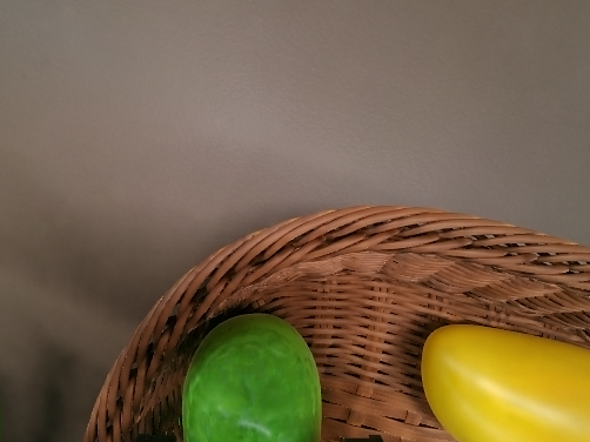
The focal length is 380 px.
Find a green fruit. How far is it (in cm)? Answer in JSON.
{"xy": [239, 427], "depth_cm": 13.5}
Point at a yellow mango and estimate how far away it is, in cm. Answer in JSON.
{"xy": [484, 368], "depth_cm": 16.2}
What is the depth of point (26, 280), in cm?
22.0
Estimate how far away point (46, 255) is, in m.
0.22
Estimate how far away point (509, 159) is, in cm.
21.5
